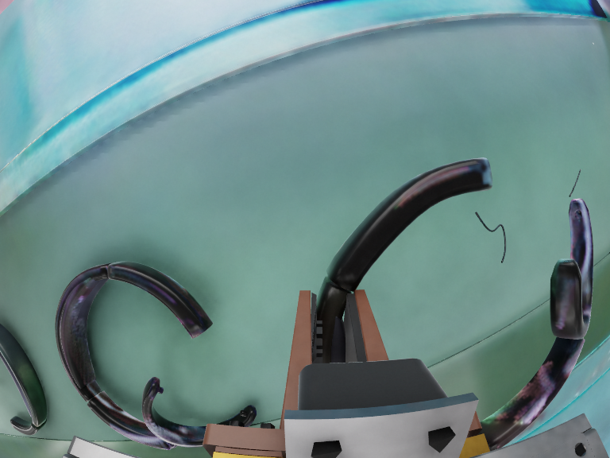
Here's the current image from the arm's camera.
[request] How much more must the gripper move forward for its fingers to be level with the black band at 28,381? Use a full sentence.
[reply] Moving straight along its axis, the tool tip reaches the level of the black band at 28,381 after 5 mm.
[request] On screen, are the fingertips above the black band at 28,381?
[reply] Yes.
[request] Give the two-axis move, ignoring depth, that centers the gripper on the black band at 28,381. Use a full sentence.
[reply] Getting the TCP in line with the black band at 28,381 takes 315 mm left and 153 mm down.
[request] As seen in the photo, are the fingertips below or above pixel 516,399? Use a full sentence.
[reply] The fingertips appear above pixel 516,399 in the photo.
